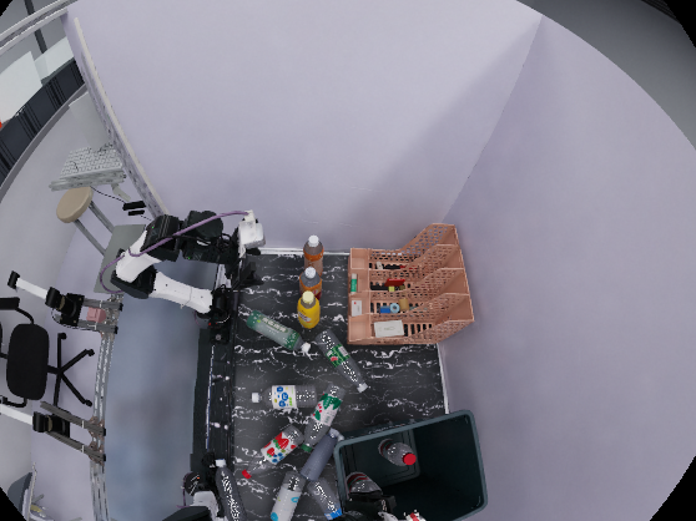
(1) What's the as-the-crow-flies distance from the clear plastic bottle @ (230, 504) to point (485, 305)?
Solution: About 0.936 m
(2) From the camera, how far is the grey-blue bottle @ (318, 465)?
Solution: About 0.674 m
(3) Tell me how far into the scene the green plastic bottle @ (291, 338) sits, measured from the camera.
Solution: About 0.852 m
